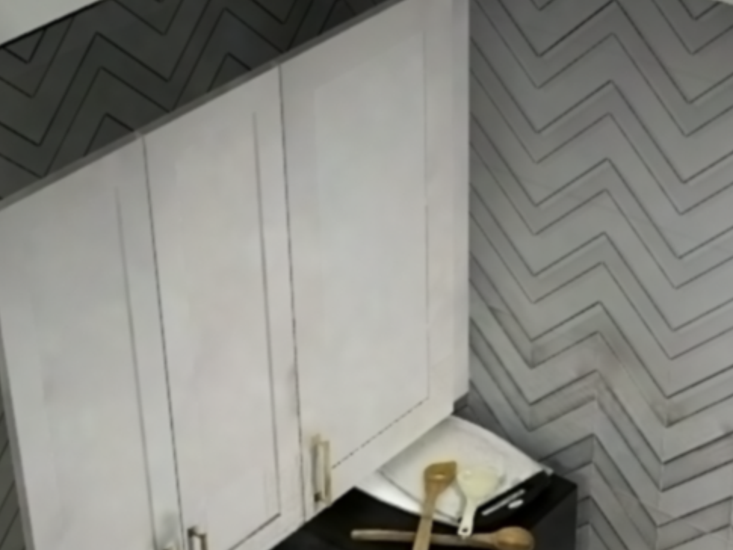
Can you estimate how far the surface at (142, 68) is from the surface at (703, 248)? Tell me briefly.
100cm or so.
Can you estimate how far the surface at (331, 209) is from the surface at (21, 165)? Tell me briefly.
53cm or so.
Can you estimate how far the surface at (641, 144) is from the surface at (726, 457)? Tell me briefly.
60cm or so.
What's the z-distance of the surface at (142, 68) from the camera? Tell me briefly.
Around 318cm.
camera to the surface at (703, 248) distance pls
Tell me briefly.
That's 321cm.
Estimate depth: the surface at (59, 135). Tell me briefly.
The depth is 307cm.
